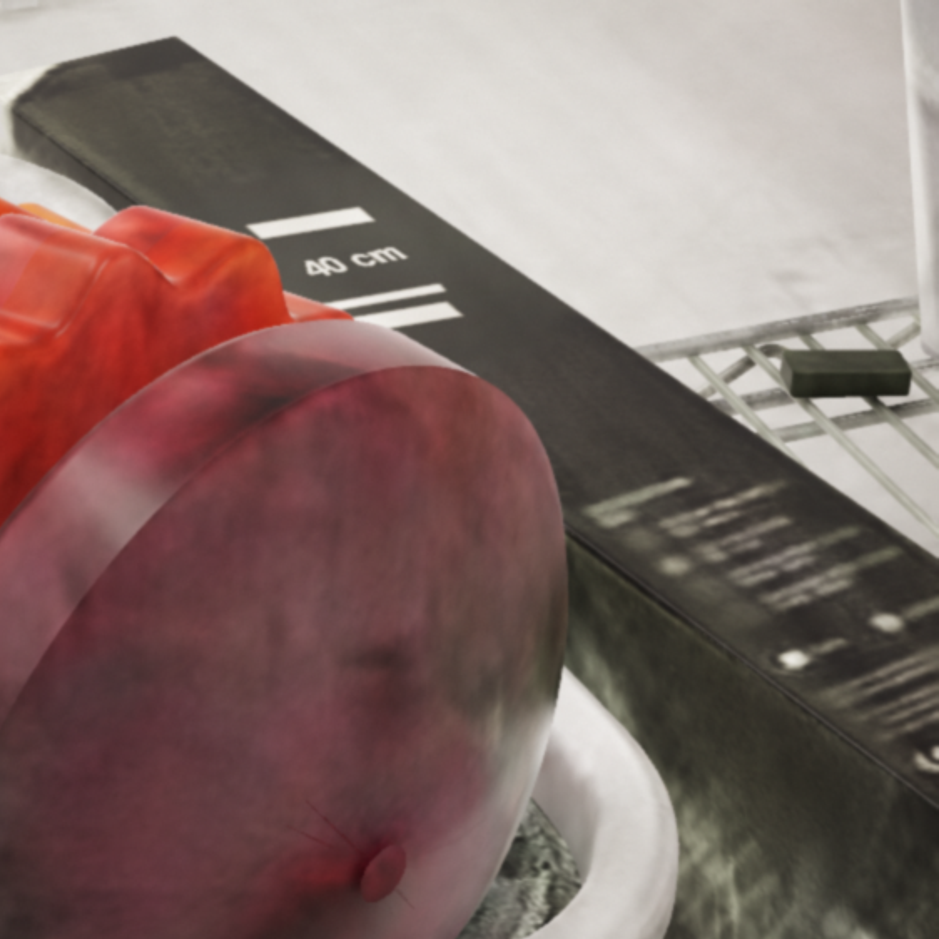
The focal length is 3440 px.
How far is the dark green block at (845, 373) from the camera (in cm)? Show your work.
Physical size ≈ 3.9 cm
Endpoints: (780, 373), (911, 373)
Size in pixels = 911 - 780 = 131 px
Depth = focal length × physical size / size in pixels = 3440 × 3.9 / 131 = 102.4 cm
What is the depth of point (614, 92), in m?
1.525
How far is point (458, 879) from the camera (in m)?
0.590
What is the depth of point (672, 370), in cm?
131.7
